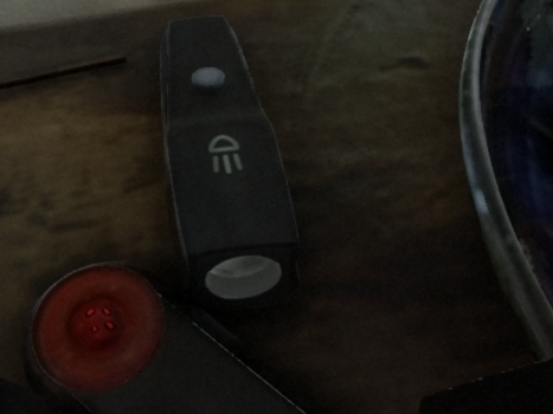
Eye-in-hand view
how wide would u say the black torch at x=223, y=147 is
1: 19 millimetres 2: 31 millimetres
Answer: 2
Depth of the black torch at x=223, y=147 from the viewer?
1: 41 millimetres 2: 81 millimetres 3: 21 millimetres 4: 159 millimetres
Answer: 4
